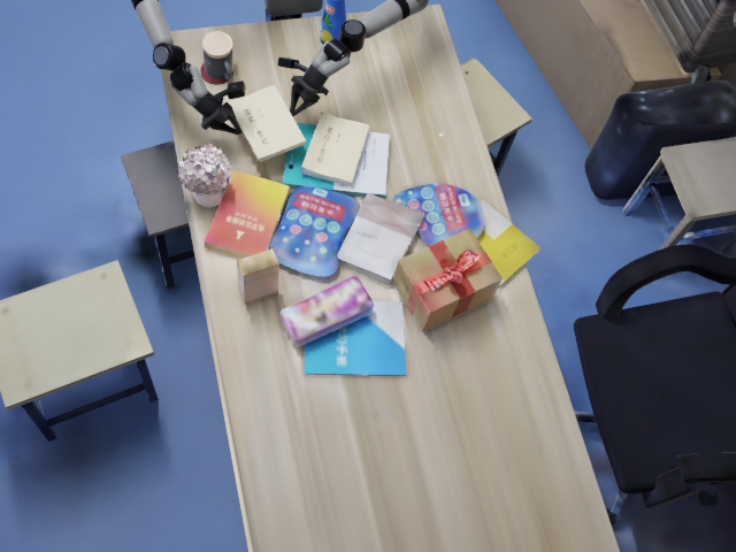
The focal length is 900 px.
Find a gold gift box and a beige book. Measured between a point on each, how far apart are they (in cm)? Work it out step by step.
Gold gift box: at (455, 281), depth ≈ 210.6 cm
Beige book: at (332, 143), depth ≈ 240.6 cm
Gap in the image plane ≈ 47.3 cm
Depth gap = 240.6 - 210.6 = 30.0 cm
Total distance = √(gap in the image plane² + depth gap²) = √(47.3² + 30.0²) = 56.0 cm
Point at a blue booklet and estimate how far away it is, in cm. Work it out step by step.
Position in the image: (344, 350)
Edge pixels: (317, 338), (404, 338)
Size in the image = 404 - 317 = 87 px
True size ≈ 21.3 cm
Distance = focal length · true size / size in the image = 900 · 21.3 / 87 = 220.3 cm
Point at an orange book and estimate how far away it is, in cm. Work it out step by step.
Position in the image: (253, 211)
Edge pixels: (218, 206), (275, 227)
Size in the image = √((275 - 218)² + (227 - 206)²) = 61 px
True size ≈ 15.6 cm
Distance = focal length · true size / size in the image = 900 · 15.6 / 61 = 230.2 cm
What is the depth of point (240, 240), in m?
2.26
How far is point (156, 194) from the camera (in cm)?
269.0
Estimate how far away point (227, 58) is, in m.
2.44
